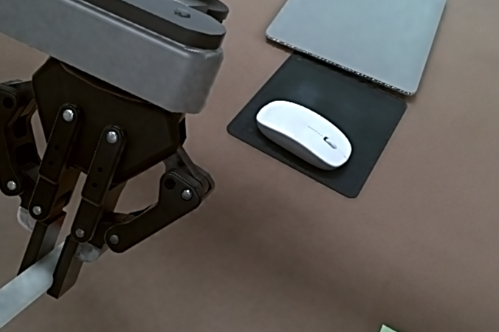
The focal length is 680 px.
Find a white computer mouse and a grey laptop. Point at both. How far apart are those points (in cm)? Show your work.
White computer mouse: at (311, 141), depth ≈ 74.2 cm
Grey laptop: at (331, 23), depth ≈ 94.7 cm
Difference across the image ≈ 16.8 cm
Depth difference = 94.7 - 74.2 = 20.5 cm
Total distance = √(difference across the image² + depth difference²) = √(16.8² + 20.5²) = 26.5 cm
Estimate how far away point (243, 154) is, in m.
0.742
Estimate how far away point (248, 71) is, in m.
0.852
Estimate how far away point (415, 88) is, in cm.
87.6
